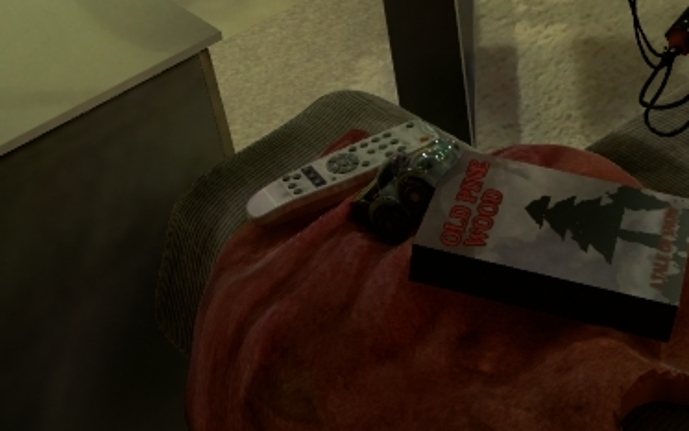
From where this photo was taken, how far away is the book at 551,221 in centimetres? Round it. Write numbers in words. Eighty-six centimetres
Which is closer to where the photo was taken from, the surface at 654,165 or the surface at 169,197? The surface at 169,197
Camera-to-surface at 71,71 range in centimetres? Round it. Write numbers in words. One hundred fourteen centimetres
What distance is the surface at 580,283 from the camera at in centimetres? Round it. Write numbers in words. Eighty-two centimetres
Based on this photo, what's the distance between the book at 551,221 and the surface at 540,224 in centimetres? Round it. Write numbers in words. One centimetre
